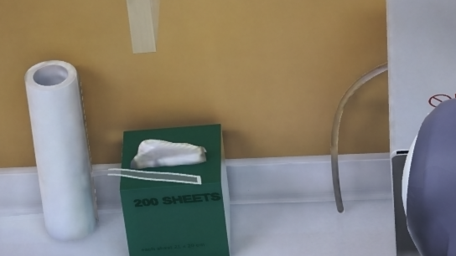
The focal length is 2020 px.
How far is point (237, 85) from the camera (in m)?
2.390
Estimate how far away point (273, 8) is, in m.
2.334
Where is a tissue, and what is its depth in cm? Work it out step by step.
Location: (169, 152)
Opposite edges: (135, 154), (205, 149)
Span in the image = sqrt((205 - 135)^2 + (154 - 149)^2) = 70 px
Physical span: about 8.0 cm
Depth = focal length * physical span / span in the image = 2020 * 8.0 / 70 = 230.9 cm
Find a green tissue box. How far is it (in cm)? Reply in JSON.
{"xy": [186, 203], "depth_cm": 231.2}
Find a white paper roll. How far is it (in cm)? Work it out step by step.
Location: (59, 200)
Opposite edges: (35, 154), (89, 146)
Span in the image = sqrt((89 - 35)^2 + (154 - 146)^2) = 55 px
Physical span: about 6.6 cm
Depth = focal length * physical span / span in the image = 2020 * 6.6 / 55 = 242.4 cm
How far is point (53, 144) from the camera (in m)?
2.343
